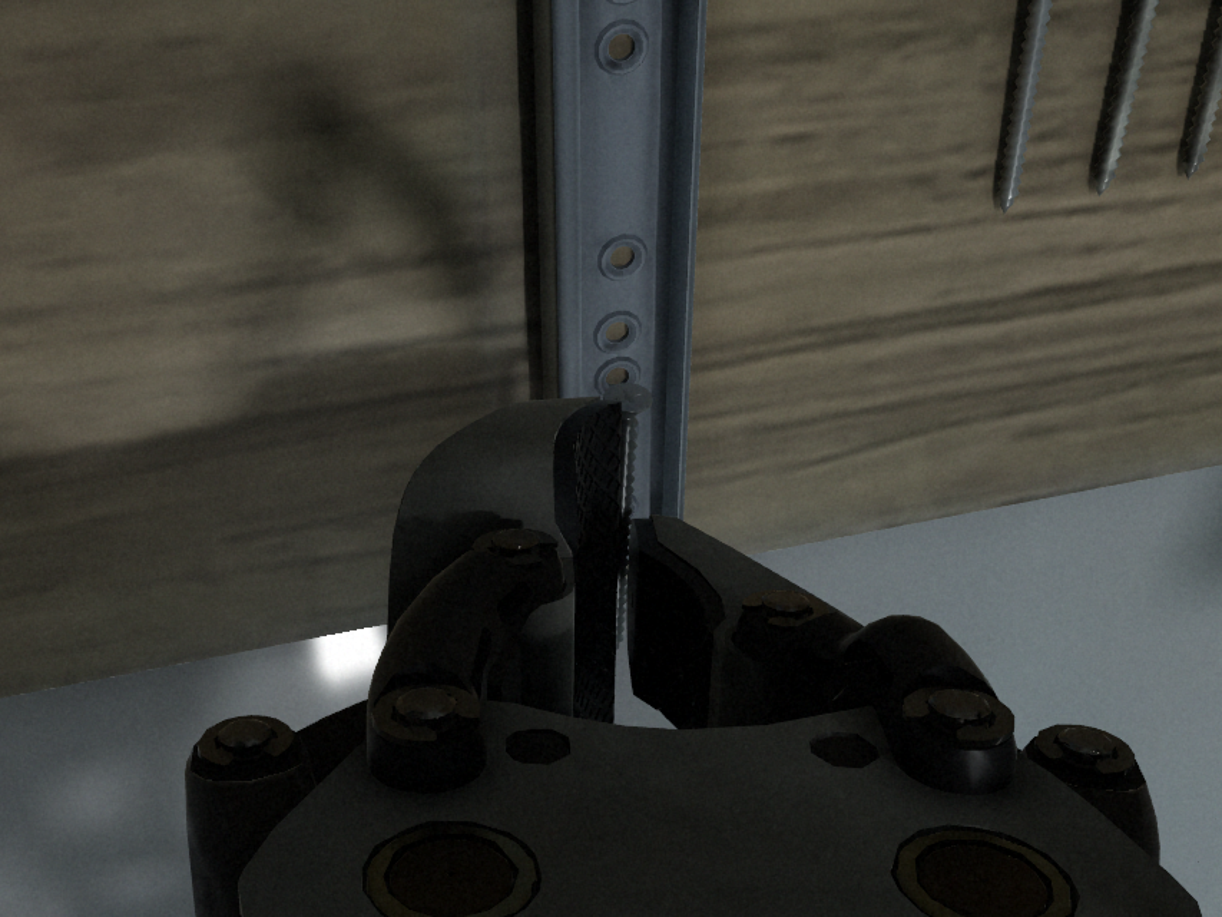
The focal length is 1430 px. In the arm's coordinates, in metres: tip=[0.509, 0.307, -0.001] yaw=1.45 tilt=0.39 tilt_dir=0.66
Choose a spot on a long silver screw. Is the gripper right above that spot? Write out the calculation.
Long silver screw: pixel (1131, 76)
Spot straight below the gripper: (573, 474)
Offset right in the image ~ 0.086 m
Offset up in the image ~ 0.054 m
Image right, in the arm's axes = (cos(yaw), sin(yaw)) = (cos(1.45), sin(1.45)) = (0.121, 0.993)
Image up, in the arm's axes = (-sin(yaw), cos(yaw)) = (-0.993, 0.121)
Move = offset right * image right + offset up * image up = 0.086 * (0.121, 0.993) + 0.054 * (-0.993, 0.121) = (-0.043, 0.092) m
Goal = tip + move = (0.509, 0.307) + (-0.043, 0.092) = (0.466, 0.399) m
Distance to move = sqrt((-0.043)**2 + 0.092**2) = 0.102 m
Lined up (within 0.02 m)? 0.102 >= 0.02, so no
